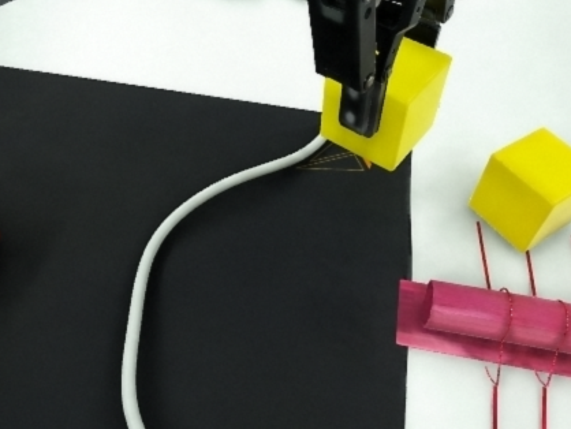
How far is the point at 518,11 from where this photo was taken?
1.801ft

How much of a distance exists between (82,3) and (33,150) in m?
0.199

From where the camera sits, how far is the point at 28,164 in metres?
0.390

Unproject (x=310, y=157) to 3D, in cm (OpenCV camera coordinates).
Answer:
(1.8, -4.1, 40.6)

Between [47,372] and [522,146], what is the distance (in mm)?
309

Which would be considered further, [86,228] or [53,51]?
[53,51]

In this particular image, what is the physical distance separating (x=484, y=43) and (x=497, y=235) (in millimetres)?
224

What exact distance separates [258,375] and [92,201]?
166 mm

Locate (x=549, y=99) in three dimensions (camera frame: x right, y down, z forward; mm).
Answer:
(218, -95, 465)

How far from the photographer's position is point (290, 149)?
16.18 inches

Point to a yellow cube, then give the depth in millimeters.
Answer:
(526, 196), 337 millimeters

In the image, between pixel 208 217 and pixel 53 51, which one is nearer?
pixel 208 217

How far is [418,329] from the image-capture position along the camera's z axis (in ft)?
1.052

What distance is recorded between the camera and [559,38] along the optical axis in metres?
0.522

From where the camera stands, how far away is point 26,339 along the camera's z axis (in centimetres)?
30.6

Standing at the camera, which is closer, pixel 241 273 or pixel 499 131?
pixel 241 273

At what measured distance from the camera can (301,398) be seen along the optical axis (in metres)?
0.292

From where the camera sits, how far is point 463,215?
0.381m
